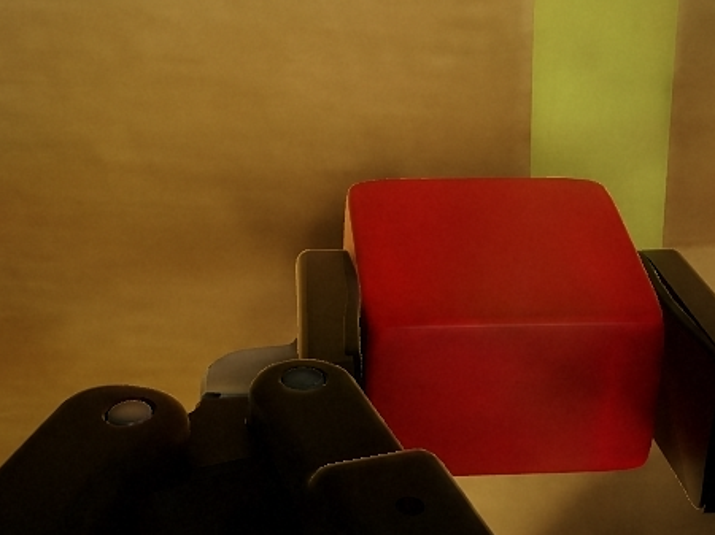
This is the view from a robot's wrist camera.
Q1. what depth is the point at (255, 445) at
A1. Roughly 12 centimetres.

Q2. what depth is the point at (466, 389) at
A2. Roughly 15 centimetres.

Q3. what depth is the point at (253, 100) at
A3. Roughly 18 centimetres.

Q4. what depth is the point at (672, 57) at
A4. Roughly 18 centimetres.

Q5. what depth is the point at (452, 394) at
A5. Roughly 15 centimetres.

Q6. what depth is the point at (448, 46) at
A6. Roughly 18 centimetres.

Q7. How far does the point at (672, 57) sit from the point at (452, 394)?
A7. ~7 centimetres

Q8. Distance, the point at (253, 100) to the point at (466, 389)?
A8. Best guess: 6 centimetres.

